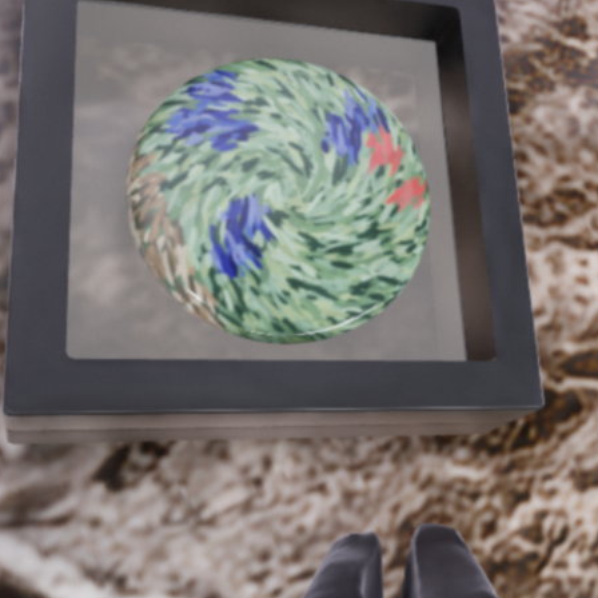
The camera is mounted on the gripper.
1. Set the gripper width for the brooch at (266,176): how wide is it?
roughly 4.2 centimetres
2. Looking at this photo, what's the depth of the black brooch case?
The camera is 16.0 centimetres from the black brooch case.
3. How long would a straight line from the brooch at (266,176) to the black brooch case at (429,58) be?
That's roughly 3.8 centimetres.
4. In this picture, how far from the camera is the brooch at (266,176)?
Approximately 13.9 centimetres.
